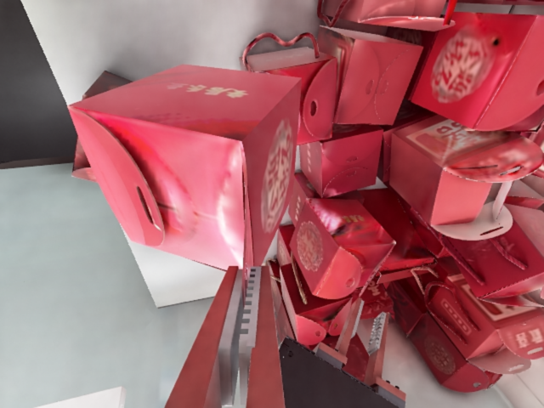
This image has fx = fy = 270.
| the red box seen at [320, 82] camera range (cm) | 28 |
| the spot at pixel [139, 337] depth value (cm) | 54 |
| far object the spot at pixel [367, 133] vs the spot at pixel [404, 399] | spot at pixel [367, 133] |
